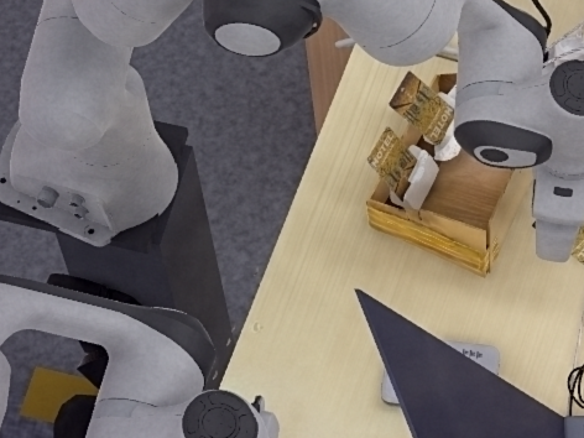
Operator: In this picture, how far from the camera is the room key card at (434, 125) in metres? No need to be exact. Leave out the unit.
Robot: 3.2
Operator: Tell me the distance from the viewpoint to the black cable at (536, 3). (in metres) No need to be exact. Leave out the unit.
Robot: 3.2
Operator: Of the spot at pixel (436, 104) and the spot at pixel (15, 259), which one is farther from the camera?
Robot: spot at pixel (15, 259)
Operator: What's the as-the-crow-flies distance from the black cable at (536, 3) to the room key card at (434, 125) in metres? No need to be exact. Leave out the unit.
Robot: 0.2
